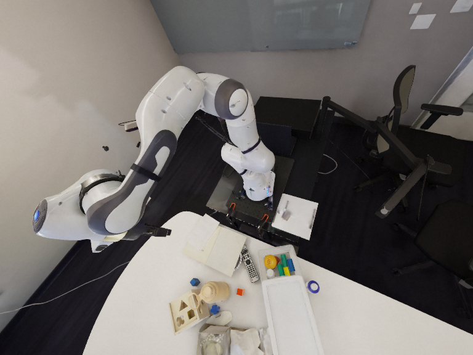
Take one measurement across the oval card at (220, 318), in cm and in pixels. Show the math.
Physical size: about 12.9 cm
Endpoints: (208, 318), (232, 318)
Apparent size = 232 - 208 = 24 px
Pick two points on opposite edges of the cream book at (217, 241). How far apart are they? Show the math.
Physical size: about 23.9 cm
Endpoints: (206, 264), (224, 228)
Apparent size = sqrt((224 - 206)^2 + (264 - 228)^2) = 40 px
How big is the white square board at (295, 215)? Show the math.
Physical size: about 21.1 cm
Endpoints: (290, 233), (301, 198)
Apparent size = sqrt((301 - 290)^2 + (233 - 198)^2) = 37 px
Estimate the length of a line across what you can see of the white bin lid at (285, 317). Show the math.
Physical size: about 20.3 cm
Endpoints: (268, 321), (313, 313)
Apparent size = sqrt((313 - 268)^2 + (321 - 313)^2) = 46 px
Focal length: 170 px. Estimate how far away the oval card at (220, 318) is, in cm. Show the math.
Distance from the camera = focal length * physical size / apparent size = 170 * 12.9 / 24 = 91.4 cm
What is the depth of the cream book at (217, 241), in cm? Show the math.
Distance from the camera = focal length * physical size / apparent size = 170 * 23.9 / 40 = 101.6 cm
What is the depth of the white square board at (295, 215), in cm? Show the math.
Distance from the camera = focal length * physical size / apparent size = 170 * 21.1 / 37 = 96.9 cm
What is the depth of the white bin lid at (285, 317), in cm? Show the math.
Distance from the camera = focal length * physical size / apparent size = 170 * 20.3 / 46 = 75.0 cm
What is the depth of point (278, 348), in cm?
73.3
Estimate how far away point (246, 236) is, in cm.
109.0
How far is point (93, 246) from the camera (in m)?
0.475
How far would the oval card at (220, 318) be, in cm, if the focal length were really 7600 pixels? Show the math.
Distance from the camera = focal length * physical size / apparent size = 7600 * 12.9 / 24 = 4085.0 cm
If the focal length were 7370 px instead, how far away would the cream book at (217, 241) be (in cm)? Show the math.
Distance from the camera = focal length * physical size / apparent size = 7370 * 23.9 / 40 = 4403.6 cm
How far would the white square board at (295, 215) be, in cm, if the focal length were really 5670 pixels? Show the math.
Distance from the camera = focal length * physical size / apparent size = 5670 * 21.1 / 37 = 3233.4 cm
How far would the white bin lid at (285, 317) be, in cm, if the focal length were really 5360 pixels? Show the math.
Distance from the camera = focal length * physical size / apparent size = 5360 * 20.3 / 46 = 2365.4 cm
